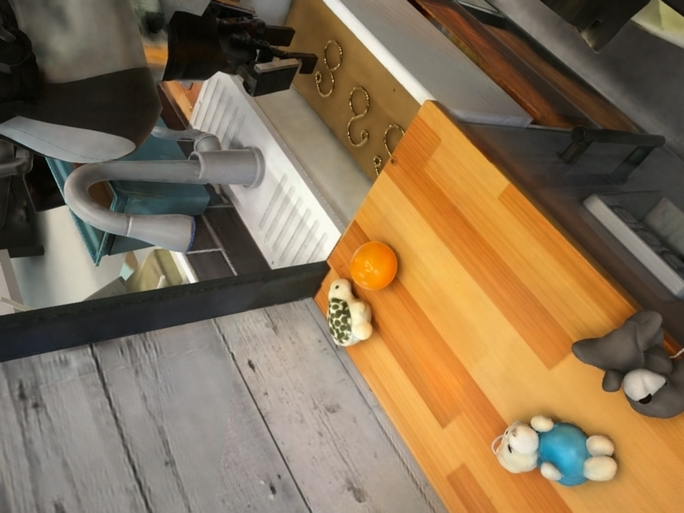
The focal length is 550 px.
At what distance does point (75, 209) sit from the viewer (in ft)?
1.602

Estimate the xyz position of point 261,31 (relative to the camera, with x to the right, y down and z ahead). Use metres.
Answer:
(-0.089, -0.248, 0.608)

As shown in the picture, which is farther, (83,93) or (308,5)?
(308,5)

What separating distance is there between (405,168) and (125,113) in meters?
0.231

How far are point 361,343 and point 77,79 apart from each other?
0.337 meters

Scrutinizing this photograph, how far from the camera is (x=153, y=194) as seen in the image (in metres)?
0.588

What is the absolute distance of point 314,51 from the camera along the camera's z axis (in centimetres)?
69.5

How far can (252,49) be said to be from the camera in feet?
1.842

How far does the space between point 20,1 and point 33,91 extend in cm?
7.1

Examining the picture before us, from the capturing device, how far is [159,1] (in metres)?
0.481

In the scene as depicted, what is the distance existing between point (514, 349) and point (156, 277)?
6.484ft

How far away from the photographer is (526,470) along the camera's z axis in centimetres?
38.7

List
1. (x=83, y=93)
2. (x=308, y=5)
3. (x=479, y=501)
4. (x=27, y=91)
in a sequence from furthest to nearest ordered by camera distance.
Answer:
(x=308, y=5) > (x=479, y=501) > (x=83, y=93) > (x=27, y=91)

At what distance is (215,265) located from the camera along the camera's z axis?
612 millimetres

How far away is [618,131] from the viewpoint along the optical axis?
0.561 meters

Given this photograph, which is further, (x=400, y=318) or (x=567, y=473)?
(x=400, y=318)

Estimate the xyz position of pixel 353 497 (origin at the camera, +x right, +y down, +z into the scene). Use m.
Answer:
(0.009, 0.199, 0.456)
